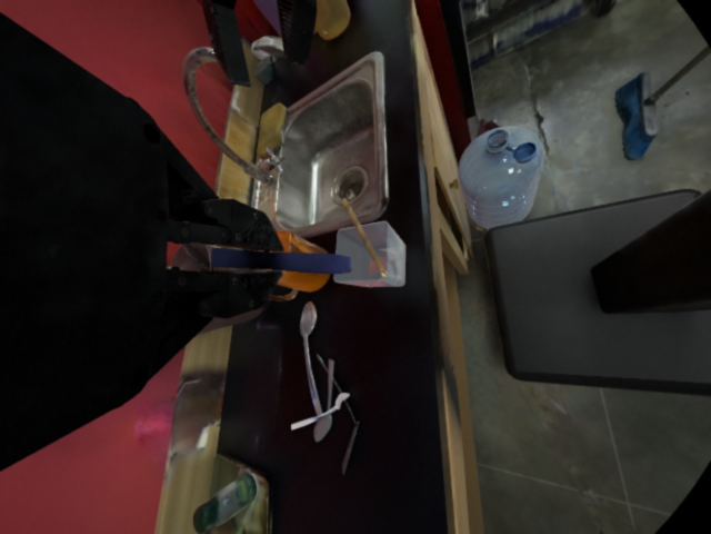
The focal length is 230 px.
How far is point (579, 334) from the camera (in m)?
0.727
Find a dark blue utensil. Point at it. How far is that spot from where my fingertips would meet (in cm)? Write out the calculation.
Where the fingertips would meet: at (266, 260), depth: about 19.7 cm
Dark blue utensil: at (298, 259), depth: about 21.0 cm
Ahead = object depth - fingertip depth = 21.0 - 19.7 = 1.3 cm
Right of the fingertips: about 2.3 cm
Down from the fingertips: about -0.1 cm
Total distance = sqrt(ahead^2 + right^2 + down^2) = sqrt(1.3^2 + 2.3^2 + (-0.1)^2) = 2.6 cm
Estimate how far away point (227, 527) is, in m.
0.411
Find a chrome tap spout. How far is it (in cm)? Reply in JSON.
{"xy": [194, 59], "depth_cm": 33.0}
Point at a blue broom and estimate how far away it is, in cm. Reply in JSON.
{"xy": [630, 96], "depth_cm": 90.2}
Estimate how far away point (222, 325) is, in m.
0.445
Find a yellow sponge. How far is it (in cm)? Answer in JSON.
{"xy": [272, 115], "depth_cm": 58.5}
